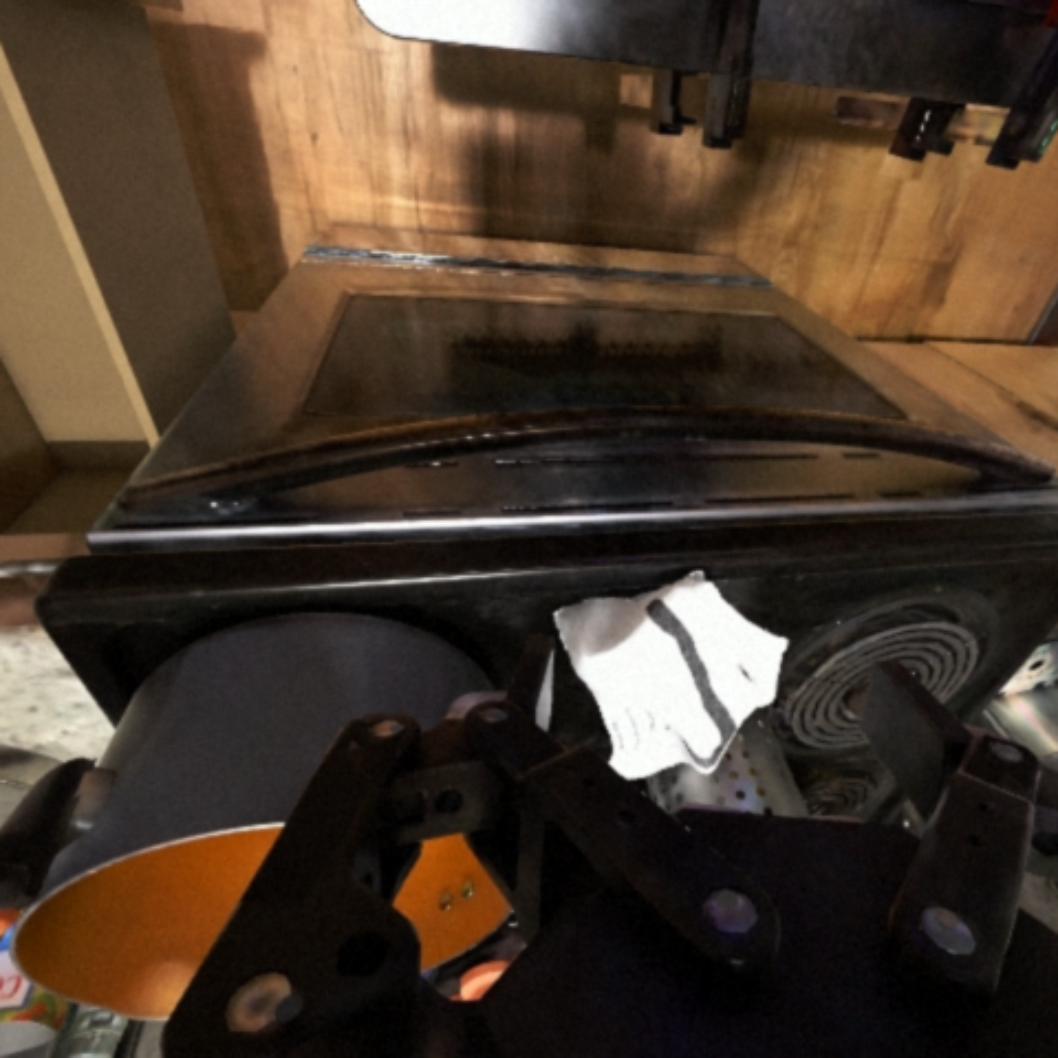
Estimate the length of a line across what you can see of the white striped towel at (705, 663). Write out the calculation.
Physical size: about 13.5 cm
Endpoints: (597, 705), (775, 637)
Apparent size = sqrt((775 - 597)^2 + (705 - 637)^2) = 191 px
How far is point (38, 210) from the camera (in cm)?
56.1
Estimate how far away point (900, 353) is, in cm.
117.6
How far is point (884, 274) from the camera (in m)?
1.275
